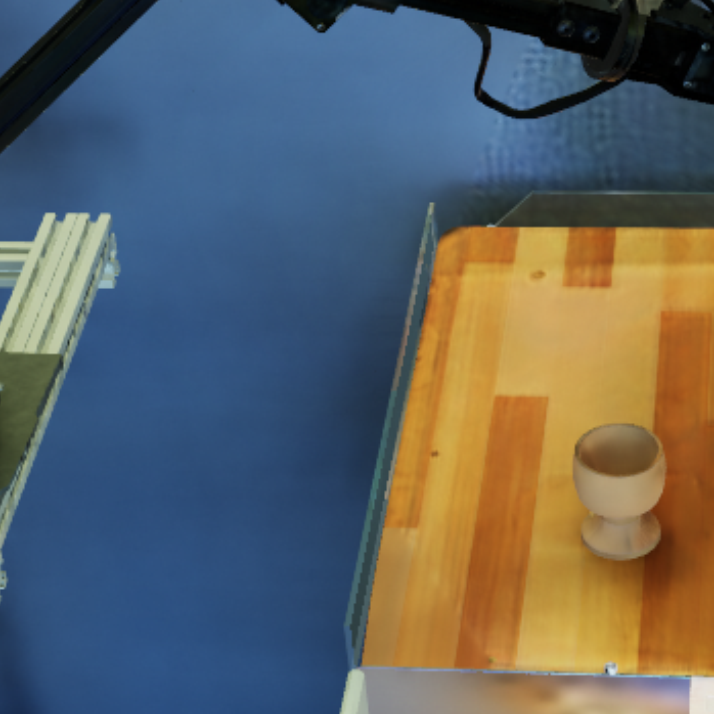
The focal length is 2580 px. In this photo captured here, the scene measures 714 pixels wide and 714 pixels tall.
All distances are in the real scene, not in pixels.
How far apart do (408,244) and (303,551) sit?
0.312 meters

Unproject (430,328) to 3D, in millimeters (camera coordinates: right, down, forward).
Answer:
(43, -17, 1506)

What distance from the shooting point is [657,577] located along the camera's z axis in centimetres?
131.4

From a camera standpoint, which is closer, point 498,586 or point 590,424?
point 498,586

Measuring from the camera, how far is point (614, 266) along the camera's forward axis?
1.542m

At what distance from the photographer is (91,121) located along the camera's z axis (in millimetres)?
1662

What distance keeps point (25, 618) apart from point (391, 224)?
1.626 feet

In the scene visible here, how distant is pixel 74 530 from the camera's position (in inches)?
75.24

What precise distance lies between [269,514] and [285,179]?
12.31 inches

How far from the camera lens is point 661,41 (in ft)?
4.258

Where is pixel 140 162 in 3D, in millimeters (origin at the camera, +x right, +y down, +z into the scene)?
(-141, -126, 1673)

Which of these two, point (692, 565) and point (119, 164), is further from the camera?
point (119, 164)

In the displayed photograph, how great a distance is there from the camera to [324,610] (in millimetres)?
1927

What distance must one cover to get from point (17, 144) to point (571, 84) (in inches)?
14.32

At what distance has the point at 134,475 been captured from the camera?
1865mm

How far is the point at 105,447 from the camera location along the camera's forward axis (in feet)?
6.047

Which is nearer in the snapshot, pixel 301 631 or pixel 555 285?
pixel 555 285
